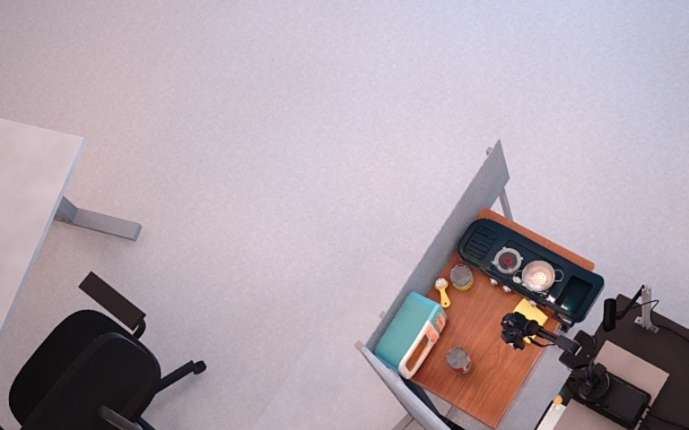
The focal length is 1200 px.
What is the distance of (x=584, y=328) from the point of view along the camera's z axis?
4.336 meters

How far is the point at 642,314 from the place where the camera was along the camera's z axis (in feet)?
11.356

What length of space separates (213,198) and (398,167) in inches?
30.19

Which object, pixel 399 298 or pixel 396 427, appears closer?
pixel 399 298

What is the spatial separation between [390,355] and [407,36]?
6.005 feet

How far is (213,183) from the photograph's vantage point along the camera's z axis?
16.122ft

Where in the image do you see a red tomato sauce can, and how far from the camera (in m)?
(456, 356), 3.584 m

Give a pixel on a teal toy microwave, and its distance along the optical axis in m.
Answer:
(409,320), 3.577 m

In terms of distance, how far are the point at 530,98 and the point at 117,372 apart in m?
1.981

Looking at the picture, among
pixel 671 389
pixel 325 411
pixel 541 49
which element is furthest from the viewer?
pixel 541 49

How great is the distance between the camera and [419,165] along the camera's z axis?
473.2cm

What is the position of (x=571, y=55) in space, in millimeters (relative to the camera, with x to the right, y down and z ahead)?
(900, -630, 4761)

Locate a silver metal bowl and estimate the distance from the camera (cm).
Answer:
(541,286), 363.1 cm

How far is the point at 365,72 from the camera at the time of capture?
494.9cm

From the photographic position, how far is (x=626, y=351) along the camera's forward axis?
3543 mm

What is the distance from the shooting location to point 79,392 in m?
3.603

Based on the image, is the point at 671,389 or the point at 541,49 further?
the point at 541,49

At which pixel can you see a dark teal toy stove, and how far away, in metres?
(584, 288), 3.635 metres

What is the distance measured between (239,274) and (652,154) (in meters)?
1.650

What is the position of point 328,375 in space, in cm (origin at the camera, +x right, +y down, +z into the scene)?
(-5.9, 60.1, 448.8)

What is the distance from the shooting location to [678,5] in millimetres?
4738
